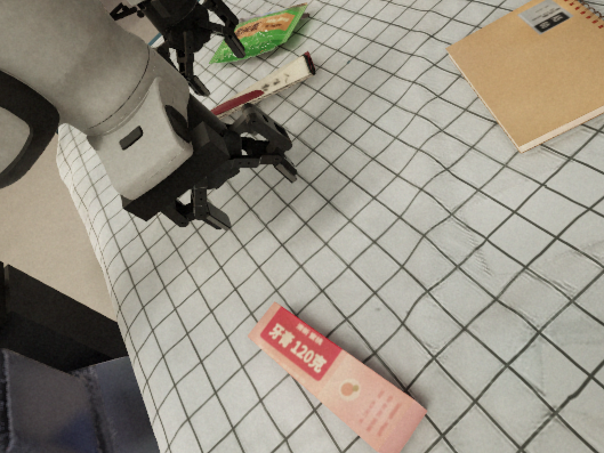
Prompt: Does the toothpaste box near (297, 354) fall at a range of less than 97cm from the camera? Return a boolean.
Response: True

Prompt: The brown spiral notebook near (542, 96) vs point (346, 411), which is nearer the lens?
Response: point (346, 411)

Prompt: What's the z-distance of point (410, 212) from the camera, in cm? Number only.
Response: 53.3

Prompt: How far into the scene is point (322, 223), counting from the camera, in cm? Number only.
Response: 59.5

Prompt: need distance the toothpaste box near (297, 354) to the brown spiral notebook near (542, 96)
Measure in cm. Number only.
Response: 36.5

Prompt: Find the depth of point (357, 252). Measure in cm. Number only.
Response: 54.2

